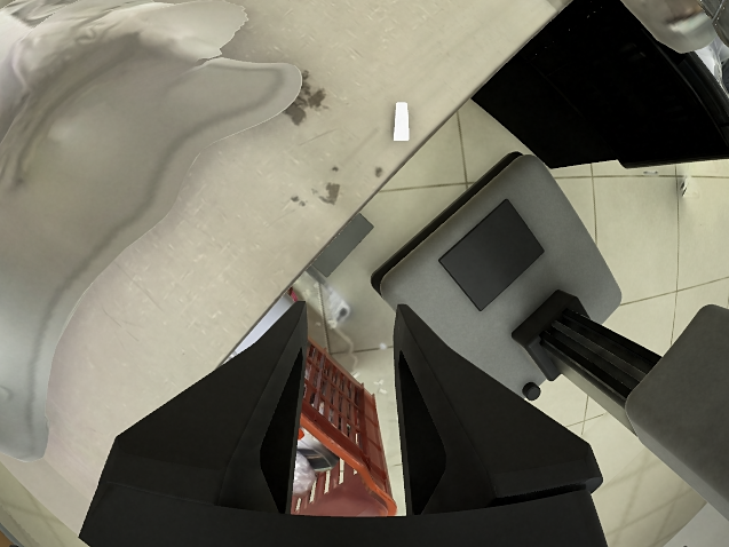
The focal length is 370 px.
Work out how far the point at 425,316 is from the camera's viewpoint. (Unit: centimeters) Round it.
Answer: 77 cm.
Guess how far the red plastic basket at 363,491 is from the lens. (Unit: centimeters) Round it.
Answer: 52 cm.
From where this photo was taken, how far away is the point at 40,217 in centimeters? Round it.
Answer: 14 cm.
